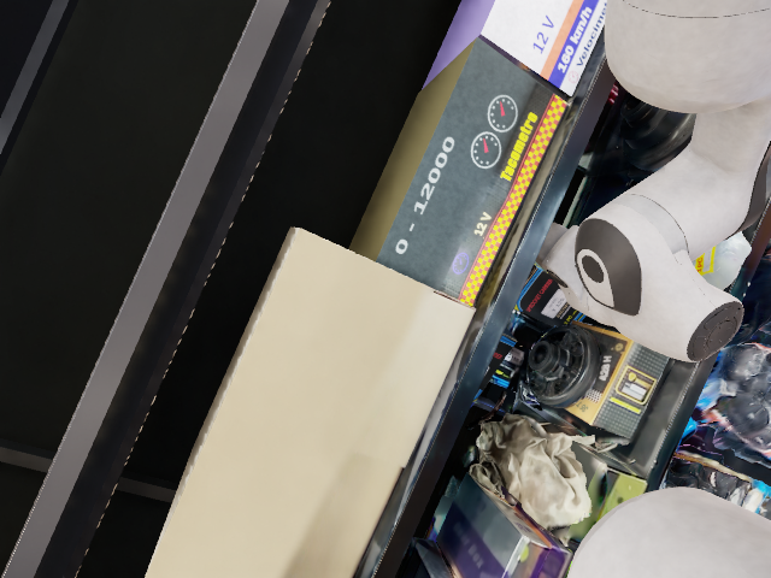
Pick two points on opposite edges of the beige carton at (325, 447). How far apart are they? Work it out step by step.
Actual size ~ 23.2 cm
Edges: (214, 399), (398, 480)
Size in the image = sqrt((398 - 214)**2 + (480 - 399)**2) = 201 px
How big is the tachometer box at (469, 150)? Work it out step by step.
Actual size ~ 25.8 cm
Edges: (411, 278), (511, 61)
Size in the image = sqrt((511 - 411)**2 + (278 - 61)**2) = 239 px
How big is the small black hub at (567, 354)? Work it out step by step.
Actual size ~ 12.4 cm
Edges: (543, 403), (581, 327)
Size in the image = sqrt((581 - 543)**2 + (403 - 327)**2) = 85 px
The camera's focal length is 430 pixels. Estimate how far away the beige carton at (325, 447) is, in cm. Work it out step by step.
Depth = focal length * actual size / size in the image = 430 * 23.2 / 201 = 49.6 cm
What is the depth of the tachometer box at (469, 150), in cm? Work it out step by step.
Depth = focal length * actual size / size in the image = 430 * 25.8 / 239 = 46.4 cm
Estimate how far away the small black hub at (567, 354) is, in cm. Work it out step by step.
Depth = focal length * actual size / size in the image = 430 * 12.4 / 85 = 62.7 cm
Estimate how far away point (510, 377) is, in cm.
73.1
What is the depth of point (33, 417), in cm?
74.1
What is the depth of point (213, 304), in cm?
79.8
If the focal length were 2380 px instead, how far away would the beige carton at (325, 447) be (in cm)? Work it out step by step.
Depth = focal length * actual size / size in the image = 2380 * 23.2 / 201 = 274.7 cm
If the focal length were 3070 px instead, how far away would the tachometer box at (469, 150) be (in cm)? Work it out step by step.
Depth = focal length * actual size / size in the image = 3070 * 25.8 / 239 = 331.4 cm
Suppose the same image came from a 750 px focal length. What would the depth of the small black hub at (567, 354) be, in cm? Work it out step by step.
Depth = focal length * actual size / size in the image = 750 * 12.4 / 85 = 109.4 cm
